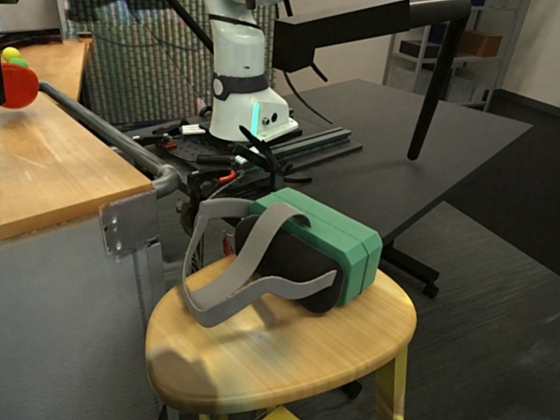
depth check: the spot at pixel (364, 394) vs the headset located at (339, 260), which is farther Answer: The spot at pixel (364, 394).
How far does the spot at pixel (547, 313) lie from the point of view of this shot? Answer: About 1.66 m.
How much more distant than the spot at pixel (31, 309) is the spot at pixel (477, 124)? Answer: About 0.85 m.
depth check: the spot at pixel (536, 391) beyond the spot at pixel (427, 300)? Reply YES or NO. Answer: NO.
